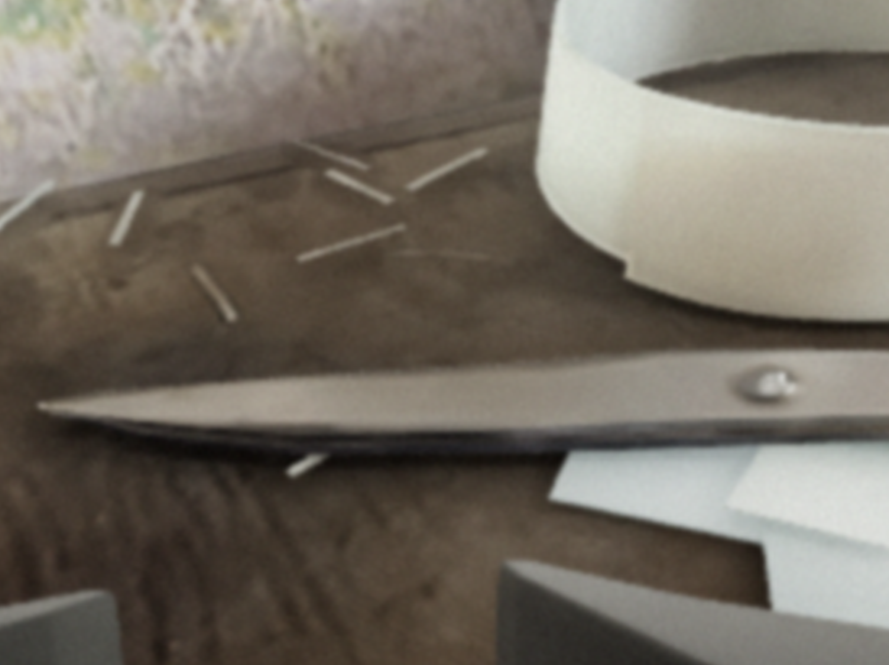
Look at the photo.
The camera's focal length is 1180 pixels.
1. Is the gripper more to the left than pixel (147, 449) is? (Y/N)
N
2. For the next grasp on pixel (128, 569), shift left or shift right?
Left
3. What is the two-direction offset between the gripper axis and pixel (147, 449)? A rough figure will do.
Left by 4cm and down by 2cm
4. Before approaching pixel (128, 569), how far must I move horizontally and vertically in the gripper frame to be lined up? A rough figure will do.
Left by 4cm and down by 3cm
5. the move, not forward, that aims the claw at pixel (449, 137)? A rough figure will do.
Right by 2cm and up by 2cm
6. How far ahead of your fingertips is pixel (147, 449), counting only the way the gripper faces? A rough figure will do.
12cm
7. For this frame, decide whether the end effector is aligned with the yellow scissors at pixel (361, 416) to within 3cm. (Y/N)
Y
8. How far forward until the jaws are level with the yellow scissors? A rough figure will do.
11cm
